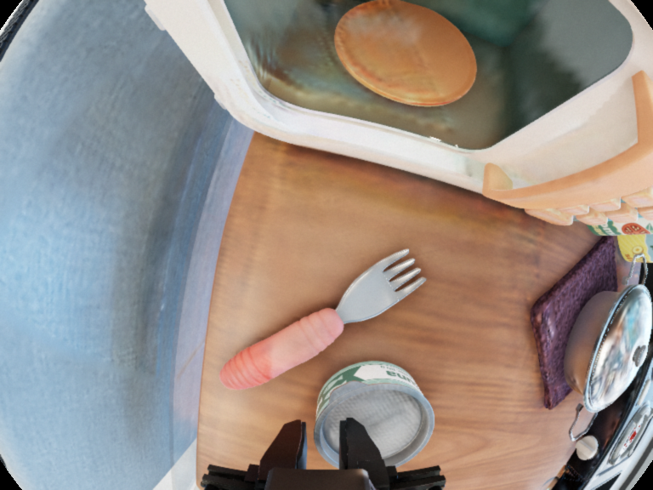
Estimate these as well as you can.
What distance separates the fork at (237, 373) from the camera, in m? 0.129 metres
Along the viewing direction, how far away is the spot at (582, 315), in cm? 12.9 centimetres
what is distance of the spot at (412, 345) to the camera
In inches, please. 5.8 inches
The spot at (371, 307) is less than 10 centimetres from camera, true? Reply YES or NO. NO
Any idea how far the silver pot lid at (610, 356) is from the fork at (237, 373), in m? 0.235 metres
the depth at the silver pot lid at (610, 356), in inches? 3.6 inches
